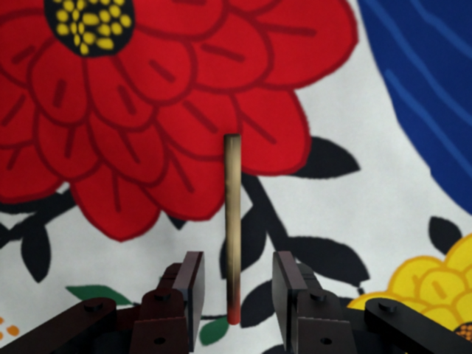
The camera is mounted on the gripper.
How far apart are the fingertips and the wooden stick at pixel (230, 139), in inches?
Answer: approx. 2.3 in
the spot at pixel (25, 128) or the spot at pixel (91, 196) closer to fingers
Answer: the spot at pixel (91, 196)
Gripper aimed at the spot at pixel (245, 339), within 1 in? Write 1 for yes and 0 for no.
Answer: 0
